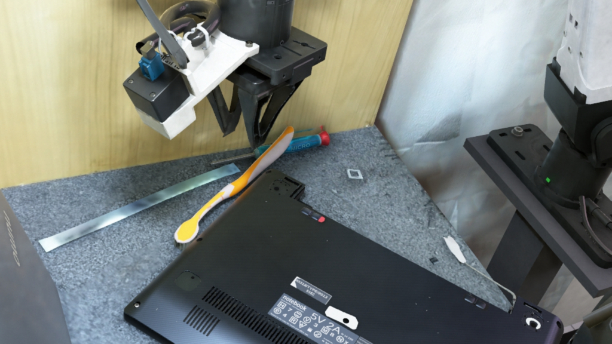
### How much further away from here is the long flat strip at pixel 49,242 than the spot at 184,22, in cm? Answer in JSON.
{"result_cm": 10.4}

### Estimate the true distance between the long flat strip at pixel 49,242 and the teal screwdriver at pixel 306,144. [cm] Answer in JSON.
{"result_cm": 27.2}

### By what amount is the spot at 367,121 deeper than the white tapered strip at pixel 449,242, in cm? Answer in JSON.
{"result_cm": 11.4}

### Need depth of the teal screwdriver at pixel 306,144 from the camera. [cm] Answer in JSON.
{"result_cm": 74.8}

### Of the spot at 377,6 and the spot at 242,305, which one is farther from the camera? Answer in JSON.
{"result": "spot at 377,6"}

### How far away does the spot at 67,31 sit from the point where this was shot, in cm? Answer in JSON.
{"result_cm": 56.8}

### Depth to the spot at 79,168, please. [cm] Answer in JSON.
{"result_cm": 66.9}

